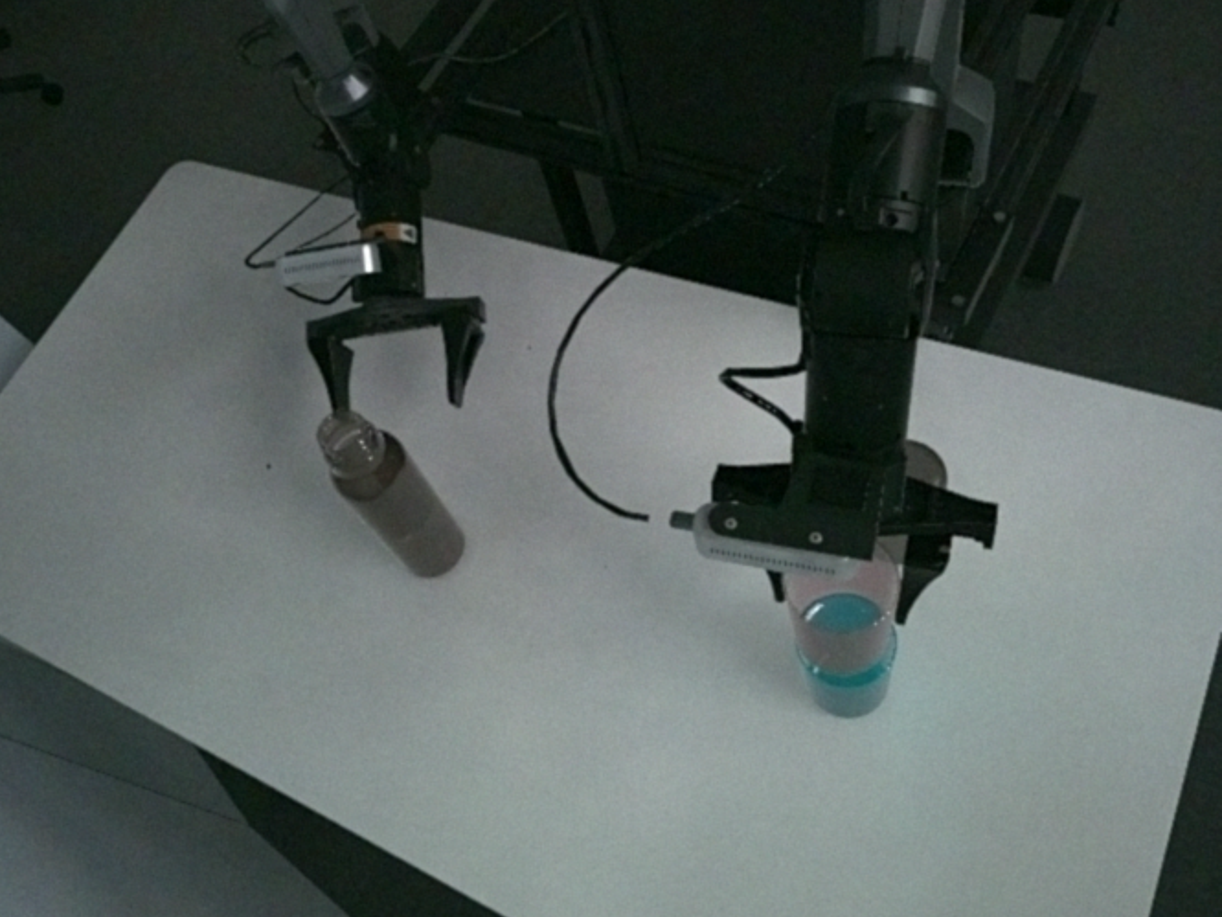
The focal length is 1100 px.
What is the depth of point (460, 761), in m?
0.916
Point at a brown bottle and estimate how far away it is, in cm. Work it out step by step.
Location: (348, 436)
Opposite edges: (360, 518), (418, 466)
Apparent span = sqrt((418 - 360)**2 + (518 - 466)**2) = 78 px
Actual span ~ 6.4 cm
Depth = focal length * actual span / apparent span = 1100 * 6.4 / 78 = 90.3 cm
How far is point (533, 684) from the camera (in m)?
0.932
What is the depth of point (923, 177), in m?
0.548
